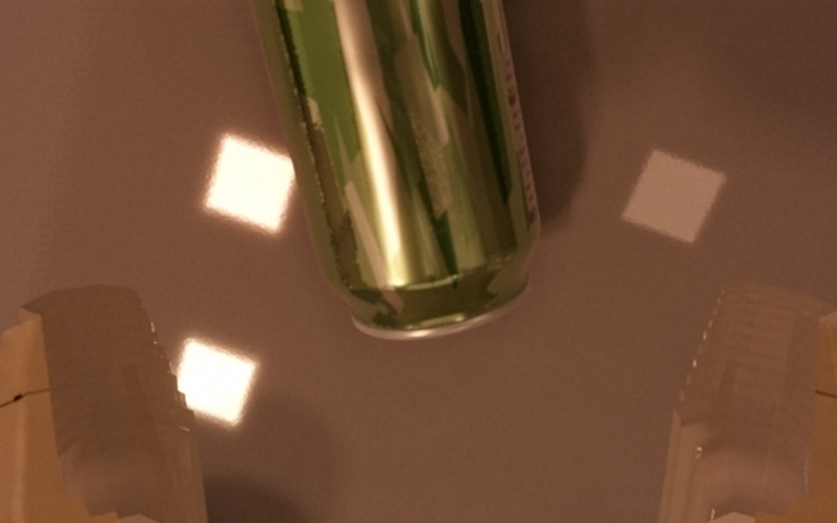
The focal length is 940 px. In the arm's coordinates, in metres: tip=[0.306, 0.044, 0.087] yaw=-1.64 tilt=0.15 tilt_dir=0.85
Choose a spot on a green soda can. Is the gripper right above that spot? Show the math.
Green soda can: at (451, 137)
Going straight down, the gripper lands at: (450, 228)
Offset right in the image ≈ -0.001 m
Offset up in the image ≈ 0.023 m
Image right, in the arm's axes = (cos(yaw), sin(yaw)) = (cos(-1.64), sin(-1.64)) = (-0.069, -0.998)
Image up, in the arm's axes = (-sin(yaw), cos(yaw)) = (0.998, -0.069)
Move = offset right × image right + offset up × image up = -0.001 × (-0.069, -0.998) + 0.023 × (0.998, -0.069) = (0.023, -0.001) m
Target = tip + move = (0.306, 0.044) + (0.023, -0.001) = (0.329, 0.043) m
Length of the move = √(0.023² + (-0.001)²) = 0.023 m
Lined up (within 0.02 m)? 0.023 ≥ 0.02, so no
